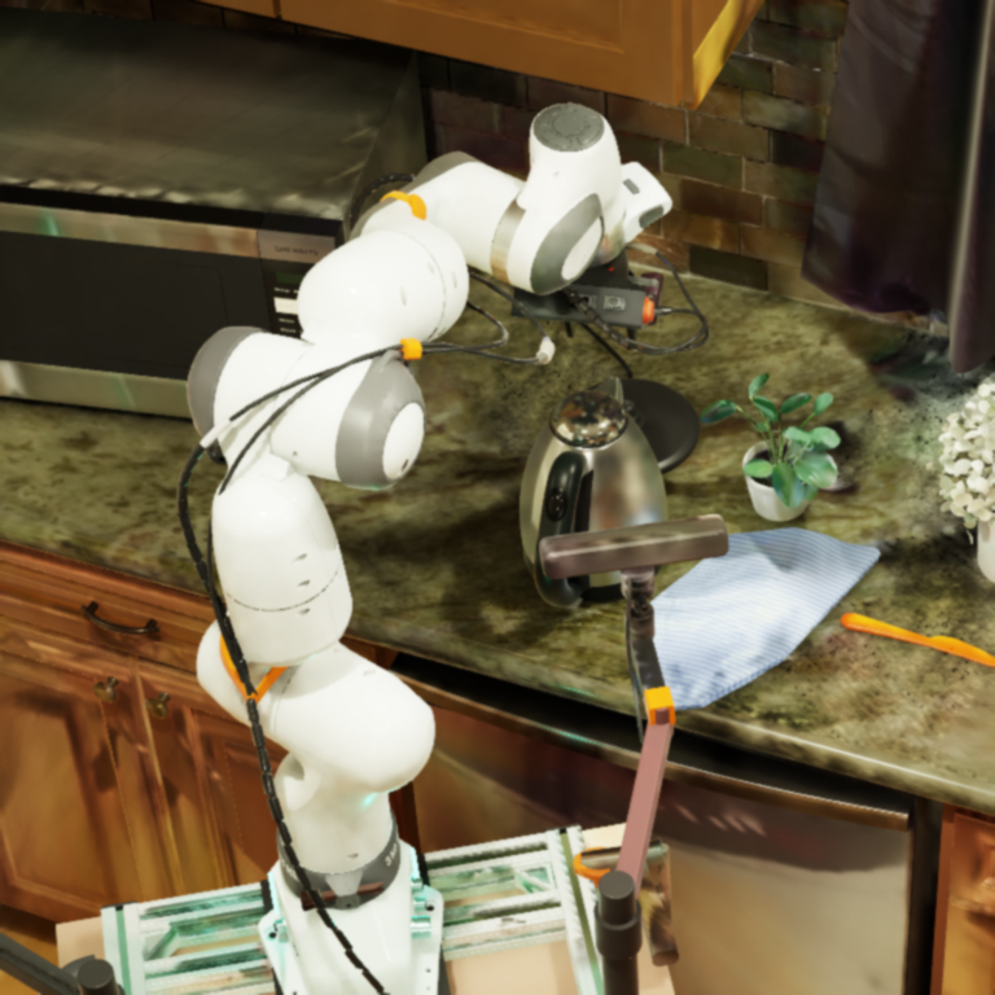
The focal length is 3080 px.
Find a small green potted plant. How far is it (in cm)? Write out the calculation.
Location: (765, 465)
Opposite edges: (751, 382), (817, 491)
Size in the image = sqrt((817 - 751)**2 + (491 - 382)**2) = 127 px
Actual size ~ 13.8 cm
Distance = focal length * actual size / size in the image = 3080 * 13.8 / 127 = 334.7 cm
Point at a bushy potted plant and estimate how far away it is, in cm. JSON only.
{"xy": [986, 533], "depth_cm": 323.1}
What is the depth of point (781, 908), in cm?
333.4
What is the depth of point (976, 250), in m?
3.299
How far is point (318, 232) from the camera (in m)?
3.274
